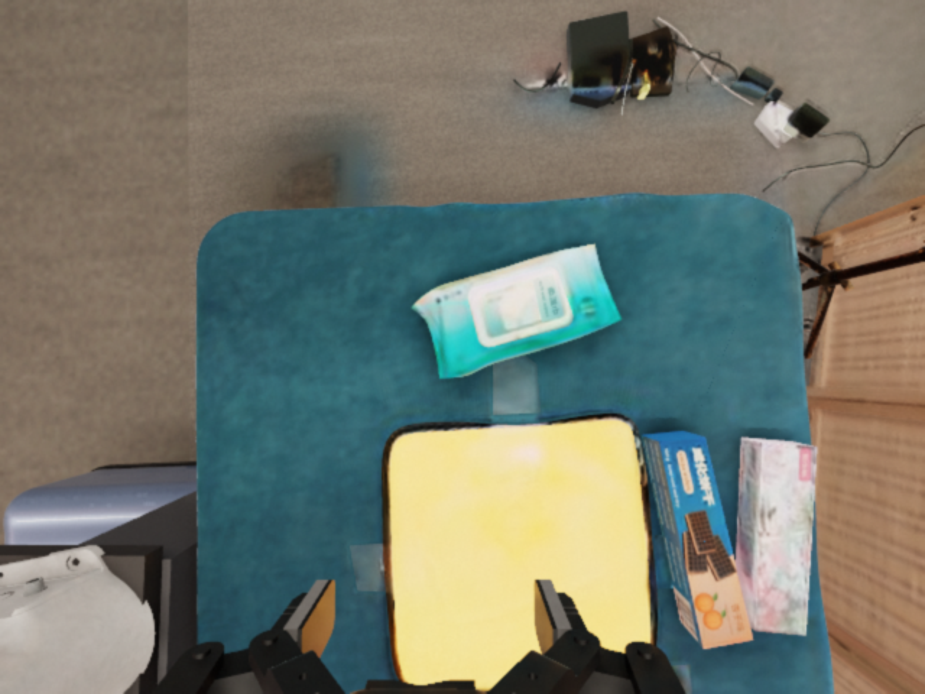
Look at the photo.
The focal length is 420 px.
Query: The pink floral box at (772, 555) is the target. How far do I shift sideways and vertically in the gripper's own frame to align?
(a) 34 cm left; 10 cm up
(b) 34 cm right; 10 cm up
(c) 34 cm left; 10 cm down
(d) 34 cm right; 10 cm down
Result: (d) 34 cm right; 10 cm down
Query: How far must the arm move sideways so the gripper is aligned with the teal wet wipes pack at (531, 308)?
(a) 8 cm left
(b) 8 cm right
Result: (b) 8 cm right
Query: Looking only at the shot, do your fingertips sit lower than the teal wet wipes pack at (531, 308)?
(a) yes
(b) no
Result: (a) yes
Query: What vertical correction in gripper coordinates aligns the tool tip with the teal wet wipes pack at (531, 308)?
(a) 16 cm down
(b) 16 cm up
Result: (b) 16 cm up
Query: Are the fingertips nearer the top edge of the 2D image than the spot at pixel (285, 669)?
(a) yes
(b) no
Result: (a) yes
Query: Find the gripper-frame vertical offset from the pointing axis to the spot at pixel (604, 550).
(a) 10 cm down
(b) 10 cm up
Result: (a) 10 cm down
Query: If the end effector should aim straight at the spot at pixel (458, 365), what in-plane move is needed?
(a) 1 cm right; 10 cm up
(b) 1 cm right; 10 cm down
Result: (a) 1 cm right; 10 cm up
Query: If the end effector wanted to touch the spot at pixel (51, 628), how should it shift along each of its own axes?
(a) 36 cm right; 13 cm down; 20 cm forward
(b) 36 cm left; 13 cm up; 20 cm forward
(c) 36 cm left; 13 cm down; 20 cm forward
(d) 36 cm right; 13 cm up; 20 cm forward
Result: (c) 36 cm left; 13 cm down; 20 cm forward
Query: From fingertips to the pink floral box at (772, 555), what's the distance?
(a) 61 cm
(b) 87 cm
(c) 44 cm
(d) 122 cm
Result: (c) 44 cm
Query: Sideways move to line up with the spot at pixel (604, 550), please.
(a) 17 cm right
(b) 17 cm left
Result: (a) 17 cm right
